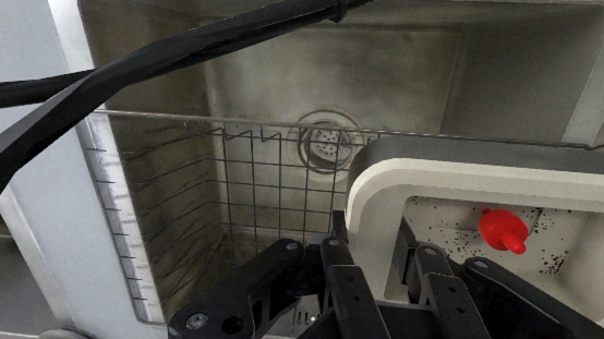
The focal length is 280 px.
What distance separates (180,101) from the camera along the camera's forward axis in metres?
0.315

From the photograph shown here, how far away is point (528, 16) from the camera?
0.705ft

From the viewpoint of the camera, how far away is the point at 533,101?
214 mm

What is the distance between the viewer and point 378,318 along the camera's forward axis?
76 mm

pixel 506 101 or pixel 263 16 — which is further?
pixel 506 101

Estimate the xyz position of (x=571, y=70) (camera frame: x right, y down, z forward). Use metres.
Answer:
(0.184, -0.068, 0.181)

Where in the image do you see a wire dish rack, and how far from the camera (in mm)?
(589,147), 187 mm

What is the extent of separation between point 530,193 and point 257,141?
1.075 ft

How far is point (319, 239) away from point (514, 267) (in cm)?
14.9

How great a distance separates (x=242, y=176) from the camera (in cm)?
42.8

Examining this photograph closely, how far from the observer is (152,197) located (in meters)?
0.282

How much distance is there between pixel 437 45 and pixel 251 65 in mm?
228

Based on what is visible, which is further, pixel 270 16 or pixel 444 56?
pixel 444 56

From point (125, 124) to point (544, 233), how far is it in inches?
12.66

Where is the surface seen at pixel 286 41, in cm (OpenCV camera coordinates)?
(-1.9, -15.7, 33.8)

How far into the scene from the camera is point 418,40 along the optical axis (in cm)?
32.0

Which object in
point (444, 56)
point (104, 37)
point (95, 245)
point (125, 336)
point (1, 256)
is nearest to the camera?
point (104, 37)

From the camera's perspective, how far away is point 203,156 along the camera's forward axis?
37.8 cm
